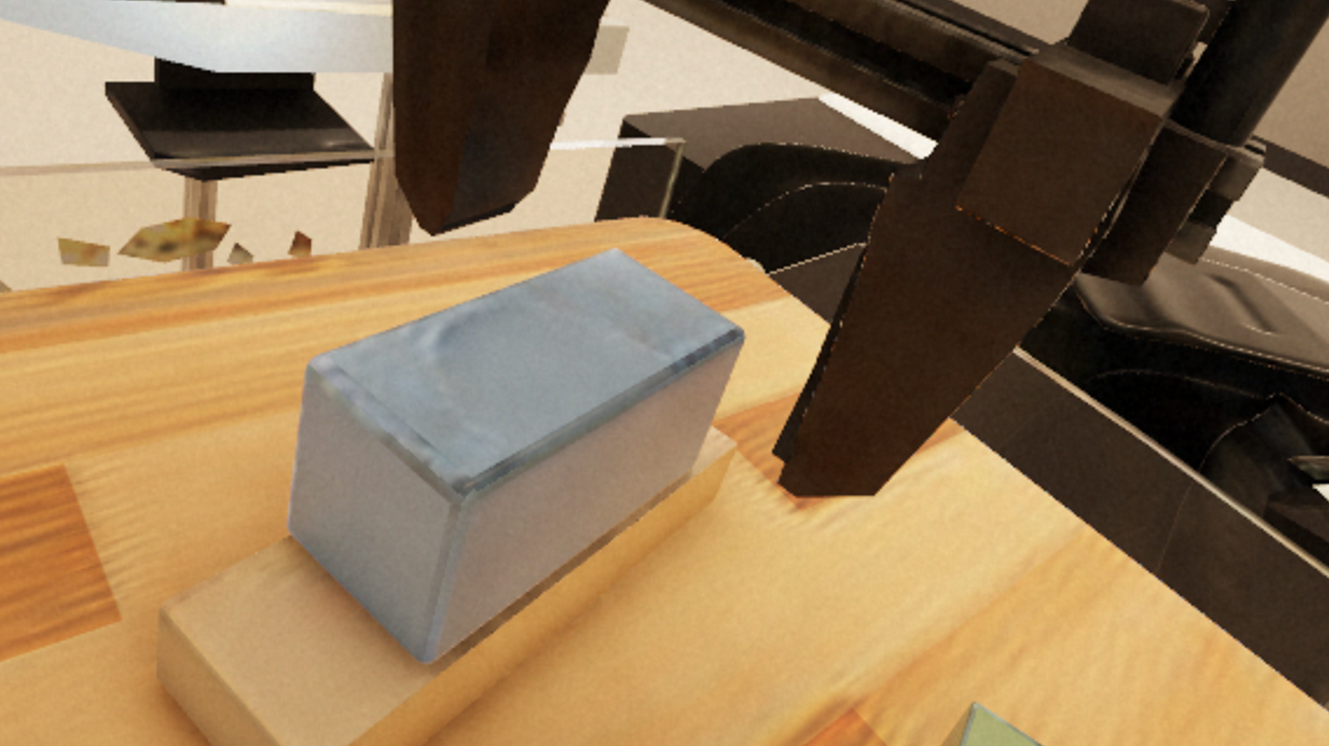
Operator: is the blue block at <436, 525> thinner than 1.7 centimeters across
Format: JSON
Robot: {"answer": false}
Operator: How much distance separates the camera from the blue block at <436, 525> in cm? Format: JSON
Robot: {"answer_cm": 9.7}
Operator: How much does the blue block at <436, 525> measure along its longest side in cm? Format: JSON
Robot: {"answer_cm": 6.3}
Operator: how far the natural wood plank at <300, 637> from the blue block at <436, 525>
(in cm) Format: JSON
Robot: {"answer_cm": 2.6}
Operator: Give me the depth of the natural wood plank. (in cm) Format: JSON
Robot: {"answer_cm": 10.7}
